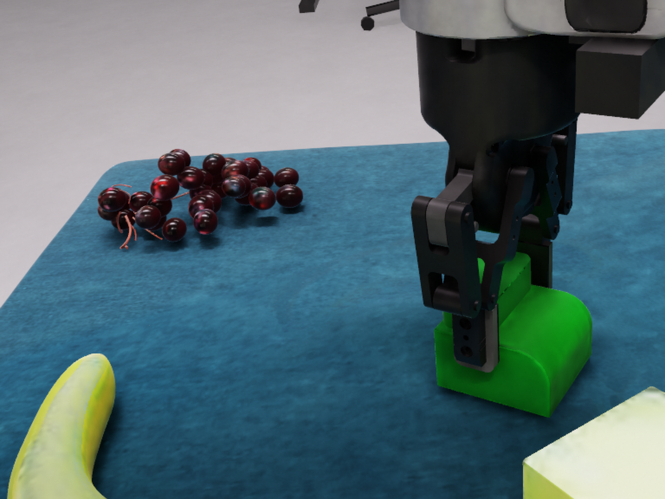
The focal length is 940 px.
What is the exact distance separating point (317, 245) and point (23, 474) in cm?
29.0

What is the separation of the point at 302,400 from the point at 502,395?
10.6cm

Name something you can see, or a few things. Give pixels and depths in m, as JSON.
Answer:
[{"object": "yellow banana", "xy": [67, 437], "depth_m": 0.445}]

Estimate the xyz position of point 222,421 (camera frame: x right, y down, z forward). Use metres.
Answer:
(-0.058, 0.091, 0.499)

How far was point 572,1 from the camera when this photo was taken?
364 millimetres

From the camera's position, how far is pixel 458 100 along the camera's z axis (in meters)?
0.409

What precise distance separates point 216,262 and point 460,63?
0.991 ft

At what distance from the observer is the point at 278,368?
1.759ft

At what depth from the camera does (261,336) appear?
56.7 cm

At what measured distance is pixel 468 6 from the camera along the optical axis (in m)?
0.380

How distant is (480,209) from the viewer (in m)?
0.430

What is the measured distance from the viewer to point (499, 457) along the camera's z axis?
452 mm

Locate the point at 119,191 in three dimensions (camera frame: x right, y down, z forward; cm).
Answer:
(-15.4, -4.2, 68.3)

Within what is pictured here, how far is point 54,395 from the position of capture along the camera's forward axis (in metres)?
0.469

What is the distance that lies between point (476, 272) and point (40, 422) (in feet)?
0.717

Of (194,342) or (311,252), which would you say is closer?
(194,342)

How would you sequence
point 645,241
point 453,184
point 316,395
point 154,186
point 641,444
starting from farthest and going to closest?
1. point 154,186
2. point 645,241
3. point 316,395
4. point 453,184
5. point 641,444
